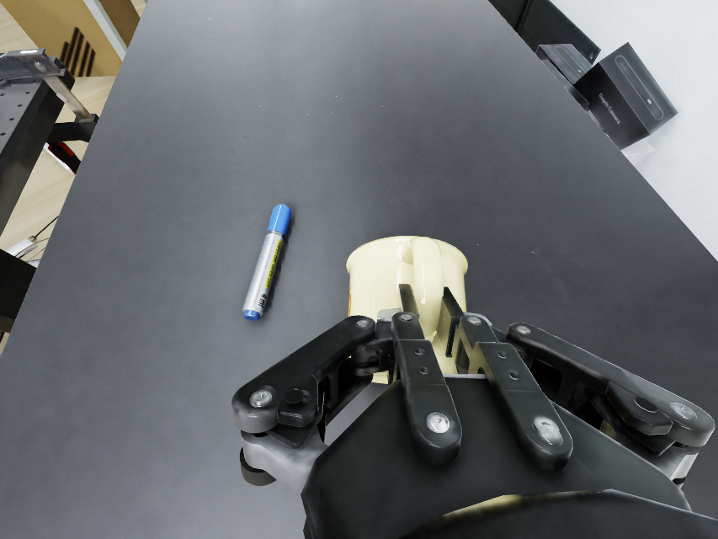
The small black box at <634, 114> has a depth from the camera of 618 mm.
From where the picture was taken, the surface at <665, 189> is about 675 mm away.
Between the surface at <51, 254> and the surface at <171, 15>, the nearer to the camera turns out to be the surface at <51, 254>.
Along the camera's viewing axis, the surface at <686, 294> is 278 mm out.
The small black box at <634, 114> lies at a distance from the surface at <686, 294> of about 579 mm.
The direct distance between the surface at <171, 15> and the surface at <51, 254> works out to 525 mm.
The camera depth at the surface at <584, 206> is 337 mm.
